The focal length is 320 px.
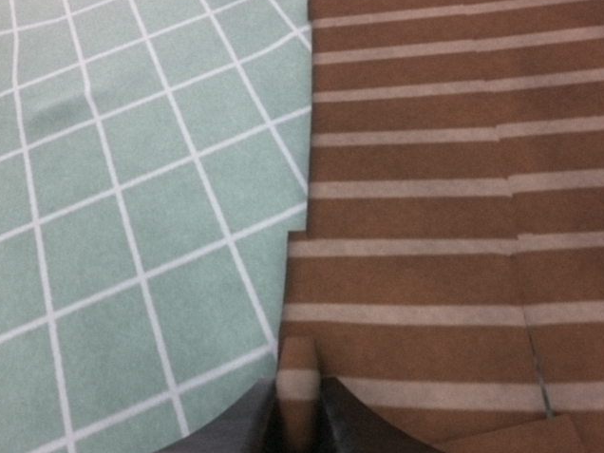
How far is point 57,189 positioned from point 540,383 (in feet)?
0.69

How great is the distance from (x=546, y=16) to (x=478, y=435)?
19.1cm

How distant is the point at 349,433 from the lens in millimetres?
55

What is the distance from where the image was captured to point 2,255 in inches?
5.48

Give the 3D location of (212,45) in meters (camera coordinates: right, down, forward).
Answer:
(-0.049, -0.095, 0.195)

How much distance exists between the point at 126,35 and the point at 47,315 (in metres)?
0.17

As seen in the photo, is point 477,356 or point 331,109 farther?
point 331,109

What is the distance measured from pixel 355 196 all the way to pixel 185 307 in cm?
8.0

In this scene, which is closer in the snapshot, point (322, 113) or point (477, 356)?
point (477, 356)

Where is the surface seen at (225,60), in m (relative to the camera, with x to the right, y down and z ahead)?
(-0.041, -0.084, 0.188)

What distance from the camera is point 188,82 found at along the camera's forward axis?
182mm

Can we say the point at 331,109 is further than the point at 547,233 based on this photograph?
Yes

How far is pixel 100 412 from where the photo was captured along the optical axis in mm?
103

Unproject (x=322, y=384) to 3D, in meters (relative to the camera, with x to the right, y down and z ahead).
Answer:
(0.006, 0.046, 0.086)

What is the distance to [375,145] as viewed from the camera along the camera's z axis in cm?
14.5

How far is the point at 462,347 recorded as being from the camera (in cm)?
10.1

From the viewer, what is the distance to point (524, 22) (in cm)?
17.3

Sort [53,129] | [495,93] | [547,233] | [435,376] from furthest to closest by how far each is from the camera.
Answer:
[53,129] → [495,93] → [547,233] → [435,376]

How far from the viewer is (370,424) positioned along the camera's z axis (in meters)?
0.06

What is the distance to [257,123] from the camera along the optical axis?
0.16 m

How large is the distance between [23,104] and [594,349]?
0.28 m

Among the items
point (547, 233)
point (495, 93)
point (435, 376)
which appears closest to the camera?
point (435, 376)

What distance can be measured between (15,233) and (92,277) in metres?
0.05
